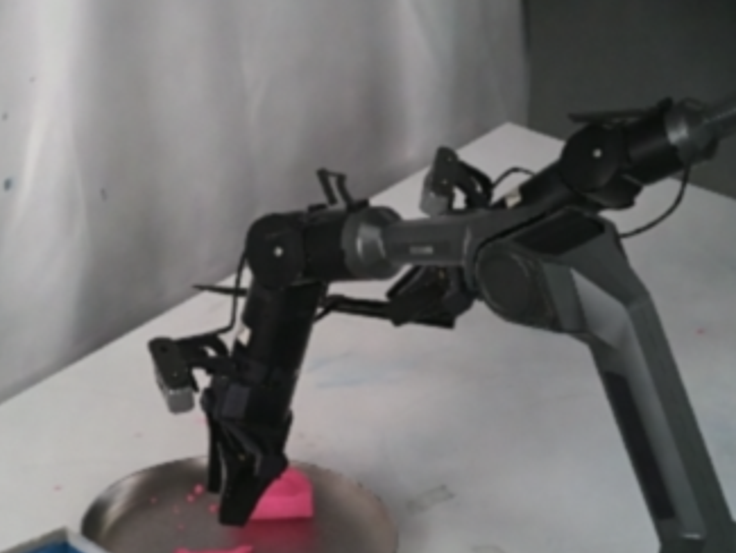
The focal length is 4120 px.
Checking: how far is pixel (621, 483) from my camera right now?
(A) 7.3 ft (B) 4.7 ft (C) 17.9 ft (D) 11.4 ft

(D)

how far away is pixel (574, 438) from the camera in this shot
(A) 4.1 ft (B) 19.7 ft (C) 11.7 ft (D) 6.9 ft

(C)

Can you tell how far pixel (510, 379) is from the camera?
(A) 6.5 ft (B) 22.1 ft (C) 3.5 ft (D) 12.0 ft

(D)

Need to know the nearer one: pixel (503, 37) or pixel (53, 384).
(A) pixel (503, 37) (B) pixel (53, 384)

(B)

